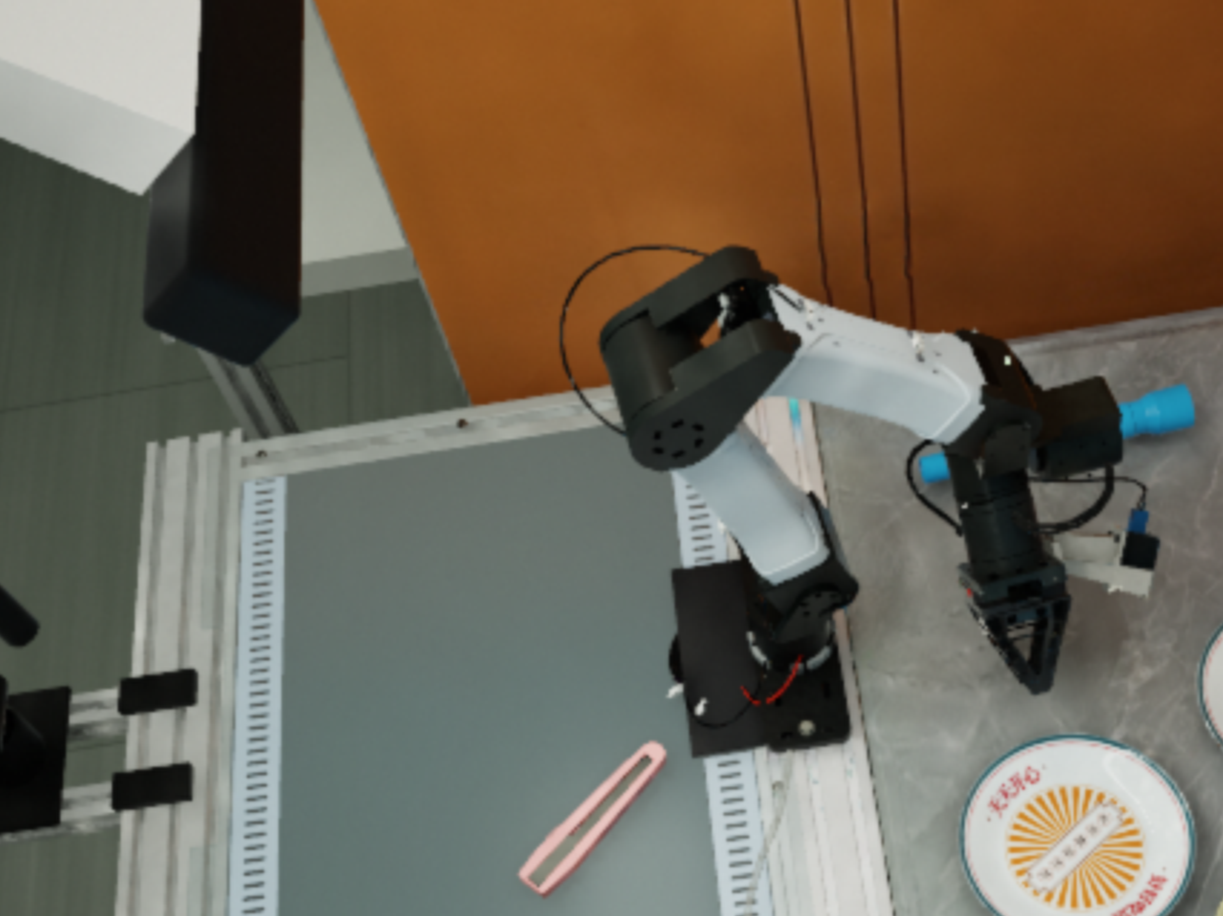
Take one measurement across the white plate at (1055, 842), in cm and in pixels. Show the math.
Real span ≈ 17.8 cm
Edges: (958, 841), (1197, 841)
Apparent span = 1197 - 958 = 239 px
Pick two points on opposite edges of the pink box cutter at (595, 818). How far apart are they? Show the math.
Real span ≈ 15.3 cm
Edges: (528, 886), (665, 749)
Apparent span = sqrt((665 - 528)^2 + (886 - 749)^2) = 194 px
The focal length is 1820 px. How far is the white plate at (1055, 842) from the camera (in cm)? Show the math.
Distance from the camera = focal length * real span / apparent span = 1820 * 17.8 / 239 = 135.5 cm
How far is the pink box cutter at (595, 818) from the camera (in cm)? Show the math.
Distance from the camera = focal length * real span / apparent span = 1820 * 15.3 / 194 = 143.5 cm
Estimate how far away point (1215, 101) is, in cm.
146.6
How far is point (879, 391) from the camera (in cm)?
121.2
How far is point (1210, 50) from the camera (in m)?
1.42
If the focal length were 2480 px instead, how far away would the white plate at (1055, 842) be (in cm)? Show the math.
Distance from the camera = focal length * real span / apparent span = 2480 * 17.8 / 239 = 184.7 cm
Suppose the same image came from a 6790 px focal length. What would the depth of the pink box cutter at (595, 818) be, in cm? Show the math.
Distance from the camera = focal length * real span / apparent span = 6790 * 15.3 / 194 = 535.5 cm
